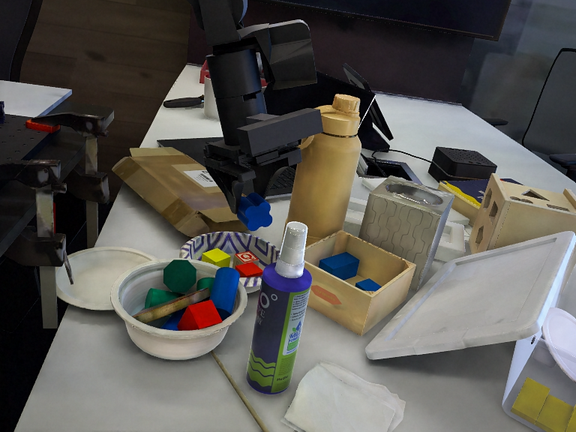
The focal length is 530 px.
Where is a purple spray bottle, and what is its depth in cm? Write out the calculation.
Pixel: (282, 337)
Edge pixels: (255, 321), (301, 329)
Size in the image = sqrt((301 - 255)**2 + (329 - 321)**2) = 47 px
Real size ~ 4.8 cm
Depth = focal length * real size / size in the image = 530 * 4.8 / 47 = 54.1 cm
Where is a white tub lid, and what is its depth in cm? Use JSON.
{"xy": [521, 275], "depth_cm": 68.5}
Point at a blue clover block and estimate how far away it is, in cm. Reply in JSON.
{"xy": [256, 219], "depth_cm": 67.6}
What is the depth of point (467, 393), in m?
0.618
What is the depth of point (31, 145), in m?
0.673
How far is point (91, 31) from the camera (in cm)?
225.9
